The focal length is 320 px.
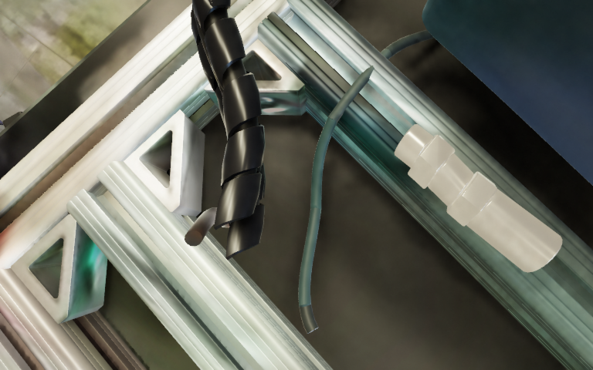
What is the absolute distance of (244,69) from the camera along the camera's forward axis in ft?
0.348

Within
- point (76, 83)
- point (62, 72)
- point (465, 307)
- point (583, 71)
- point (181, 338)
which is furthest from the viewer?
point (62, 72)

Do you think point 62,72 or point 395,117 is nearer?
point 395,117

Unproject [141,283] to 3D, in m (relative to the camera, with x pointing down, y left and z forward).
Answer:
(0.047, 0.074, 0.154)

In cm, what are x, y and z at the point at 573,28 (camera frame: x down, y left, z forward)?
(-4.2, -7.4, 8.6)

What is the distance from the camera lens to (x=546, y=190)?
18.1 cm

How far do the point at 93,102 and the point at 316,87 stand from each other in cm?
11.3

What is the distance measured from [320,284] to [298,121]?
0.097 meters

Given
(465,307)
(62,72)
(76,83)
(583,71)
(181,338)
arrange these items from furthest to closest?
(62,72) → (76,83) → (465,307) → (181,338) → (583,71)

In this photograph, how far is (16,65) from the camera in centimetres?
107.5

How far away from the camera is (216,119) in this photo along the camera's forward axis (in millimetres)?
199

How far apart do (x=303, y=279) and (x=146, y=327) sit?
0.111 m

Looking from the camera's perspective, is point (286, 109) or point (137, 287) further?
point (286, 109)

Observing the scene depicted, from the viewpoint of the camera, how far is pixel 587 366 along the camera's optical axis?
14.4 cm

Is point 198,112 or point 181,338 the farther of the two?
point 198,112

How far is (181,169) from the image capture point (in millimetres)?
161

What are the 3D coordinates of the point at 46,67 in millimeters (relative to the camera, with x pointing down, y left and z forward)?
(-389, 824, 1066)

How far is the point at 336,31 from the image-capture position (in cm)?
15.9

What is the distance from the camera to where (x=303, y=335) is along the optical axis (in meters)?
0.183

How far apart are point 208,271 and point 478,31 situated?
14.7cm

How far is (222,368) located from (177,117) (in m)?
0.122

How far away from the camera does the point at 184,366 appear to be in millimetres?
186

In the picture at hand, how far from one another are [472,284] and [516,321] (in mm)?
29
